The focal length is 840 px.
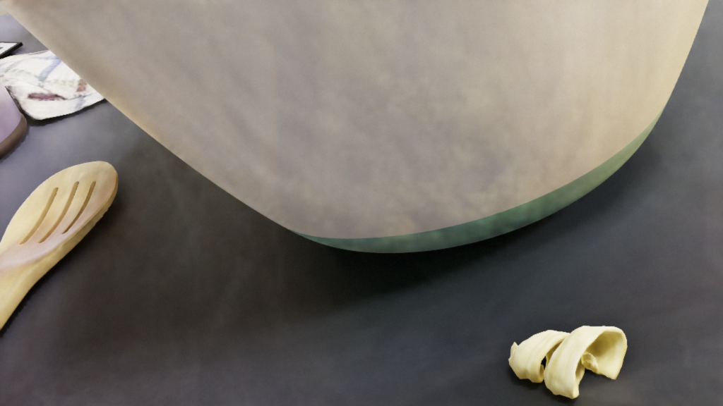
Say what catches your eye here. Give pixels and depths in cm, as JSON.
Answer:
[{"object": "wooden spoon", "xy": [63, 227], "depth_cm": 42.9}]

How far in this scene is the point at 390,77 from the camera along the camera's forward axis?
21.8 centimetres

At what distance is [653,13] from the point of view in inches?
9.45

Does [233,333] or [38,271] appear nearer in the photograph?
[233,333]

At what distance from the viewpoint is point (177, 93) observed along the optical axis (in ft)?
0.76

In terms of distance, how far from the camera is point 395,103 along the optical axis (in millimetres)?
226

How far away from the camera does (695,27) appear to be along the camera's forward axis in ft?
0.91

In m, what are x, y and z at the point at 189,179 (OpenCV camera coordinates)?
(-0.090, -0.012, 0.443)

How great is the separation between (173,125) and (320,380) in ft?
0.32

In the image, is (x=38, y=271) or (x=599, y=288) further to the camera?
(x=38, y=271)

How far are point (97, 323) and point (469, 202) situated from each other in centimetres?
17.5

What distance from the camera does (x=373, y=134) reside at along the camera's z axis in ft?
0.77

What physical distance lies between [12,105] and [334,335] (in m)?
0.38

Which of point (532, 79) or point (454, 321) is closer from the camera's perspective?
point (532, 79)

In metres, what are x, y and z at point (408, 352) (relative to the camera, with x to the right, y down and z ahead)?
(0.015, 0.049, 0.279)

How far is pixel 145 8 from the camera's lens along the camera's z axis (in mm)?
206

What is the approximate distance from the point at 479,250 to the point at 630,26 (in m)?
0.11

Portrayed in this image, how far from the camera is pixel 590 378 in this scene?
0.804ft
